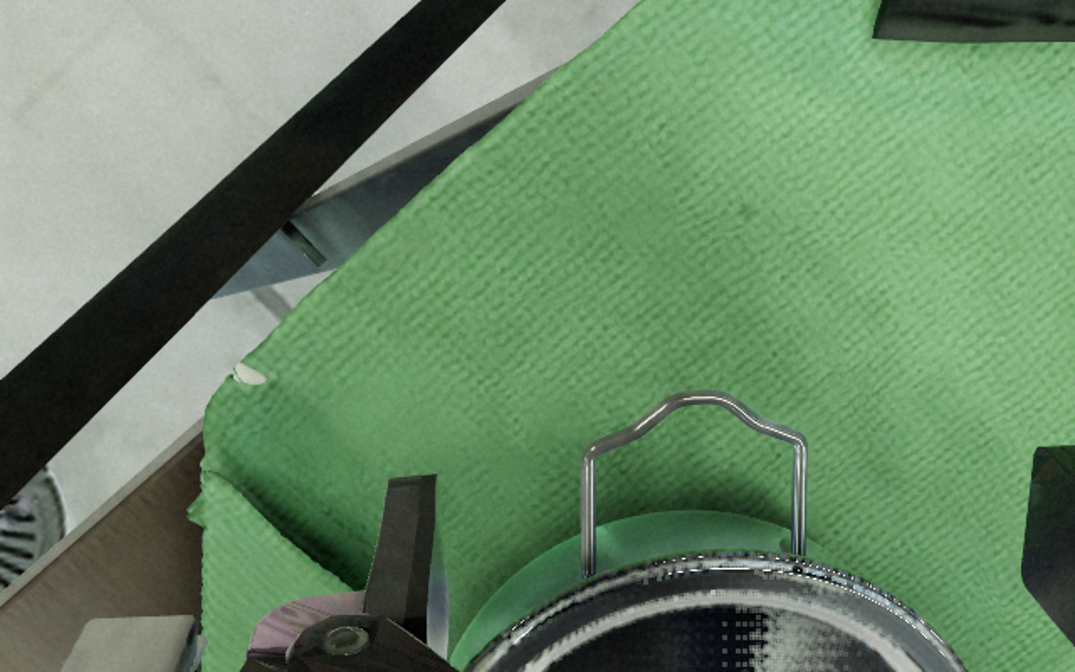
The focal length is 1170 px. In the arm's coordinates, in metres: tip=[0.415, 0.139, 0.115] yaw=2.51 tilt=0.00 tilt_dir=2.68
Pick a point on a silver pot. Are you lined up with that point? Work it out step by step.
Silver pot: at (513, 602)
Going straight down, the gripper lands at: (679, 400)
Offset right in the picture ≈ -0.030 m
Offset up in the picture ≈ -0.028 m
Picture right, in the arm's axes = (cos(yaw), sin(yaw)) = (cos(2.51), sin(2.51)) = (-0.807, 0.590)
Picture up, in the arm's axes = (-sin(yaw), cos(yaw)) = (-0.590, -0.807)
Move = offset right * picture right + offset up * picture up = -0.030 * (-0.807, 0.590) + (-0.028) * (-0.590, -0.807) = (0.041, 0.005) m
New position = tip + move = (0.415, 0.139) + (0.041, 0.005) = (0.456, 0.144) m
Length of the move = sqrt(0.041^2 + 0.005^2) = 0.041 m
Lined up (within 0.02 m)? 0.041 >= 0.02, so no
